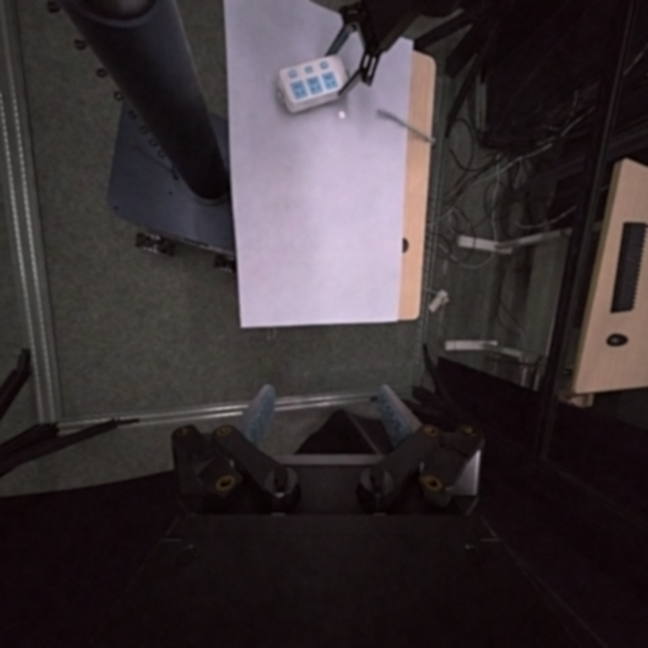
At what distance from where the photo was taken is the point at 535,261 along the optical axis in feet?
4.45

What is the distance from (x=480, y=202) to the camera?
1.51m

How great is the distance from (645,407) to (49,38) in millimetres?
3173

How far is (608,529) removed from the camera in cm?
65.7

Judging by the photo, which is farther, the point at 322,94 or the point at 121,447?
the point at 121,447

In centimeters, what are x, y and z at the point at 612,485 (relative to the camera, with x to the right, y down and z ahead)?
(106.0, 59.4, 78.1)

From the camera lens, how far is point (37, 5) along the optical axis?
82.6 cm

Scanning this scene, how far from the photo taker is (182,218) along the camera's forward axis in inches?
32.27

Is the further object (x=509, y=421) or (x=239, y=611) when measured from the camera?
(x=509, y=421)

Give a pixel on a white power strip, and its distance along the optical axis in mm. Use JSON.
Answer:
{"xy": [324, 85], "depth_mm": 515}

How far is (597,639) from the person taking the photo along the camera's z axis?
54.0 cm

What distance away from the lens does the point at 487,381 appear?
122.7 cm

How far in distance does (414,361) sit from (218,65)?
1.95 meters

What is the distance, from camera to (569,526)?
795 mm

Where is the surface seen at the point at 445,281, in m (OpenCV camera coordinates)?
(0.864, -0.304, 1.515)

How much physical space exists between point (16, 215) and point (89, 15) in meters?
1.12

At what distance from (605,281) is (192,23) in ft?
6.87

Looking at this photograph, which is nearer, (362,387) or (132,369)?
(132,369)
